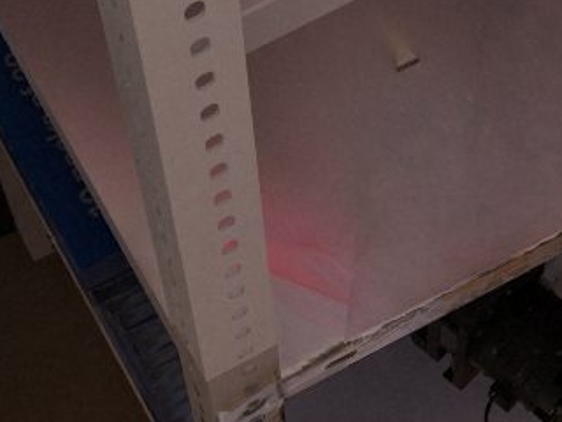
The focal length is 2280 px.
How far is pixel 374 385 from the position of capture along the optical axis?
1.479 metres

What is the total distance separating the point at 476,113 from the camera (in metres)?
1.141

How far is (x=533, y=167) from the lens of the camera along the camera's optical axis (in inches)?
44.44

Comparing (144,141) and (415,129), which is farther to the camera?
(415,129)

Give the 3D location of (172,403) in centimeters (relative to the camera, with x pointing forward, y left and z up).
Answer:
(141.8, 6.7, -12.0)

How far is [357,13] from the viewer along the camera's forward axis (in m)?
1.165

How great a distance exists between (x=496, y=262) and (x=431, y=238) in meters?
0.034

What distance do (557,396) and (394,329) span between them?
12.5 cm

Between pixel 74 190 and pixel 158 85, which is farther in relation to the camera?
pixel 74 190

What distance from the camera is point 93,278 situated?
1.188 metres

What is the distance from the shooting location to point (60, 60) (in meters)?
1.159

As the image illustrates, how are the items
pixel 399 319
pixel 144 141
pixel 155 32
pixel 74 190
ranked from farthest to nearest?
1. pixel 74 190
2. pixel 399 319
3. pixel 144 141
4. pixel 155 32

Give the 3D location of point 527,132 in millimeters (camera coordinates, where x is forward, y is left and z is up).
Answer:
(1136, -123, 39)

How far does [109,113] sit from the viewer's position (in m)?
1.147

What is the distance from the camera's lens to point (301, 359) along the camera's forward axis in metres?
1.093

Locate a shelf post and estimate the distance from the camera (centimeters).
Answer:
[204,324], 96.6 centimeters

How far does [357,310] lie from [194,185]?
279 millimetres

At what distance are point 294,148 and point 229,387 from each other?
0.144m
